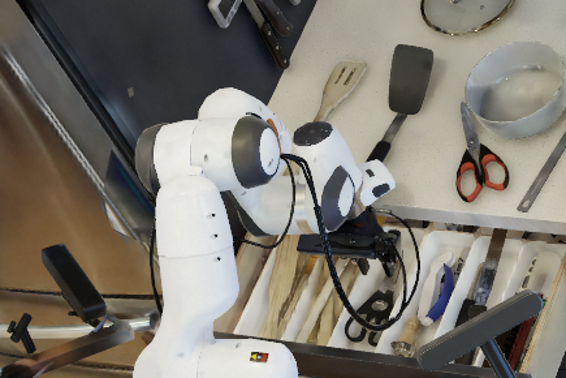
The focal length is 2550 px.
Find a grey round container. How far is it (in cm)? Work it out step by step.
Pixel: (518, 77)
Edges: (476, 118), (562, 61)
Apparent span = √((562 - 476)² + (118 - 61)²) = 103 px
True span ≈ 17.7 cm
Distance from the camera = focal length · true span / apparent span = 2550 · 17.7 / 103 = 438.2 cm
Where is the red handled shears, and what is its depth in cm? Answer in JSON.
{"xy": [491, 155], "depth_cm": 427.7}
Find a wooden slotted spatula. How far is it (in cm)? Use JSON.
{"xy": [329, 94], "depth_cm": 450.6}
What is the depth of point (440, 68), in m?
4.46
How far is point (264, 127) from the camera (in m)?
3.71
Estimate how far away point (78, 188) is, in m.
4.20
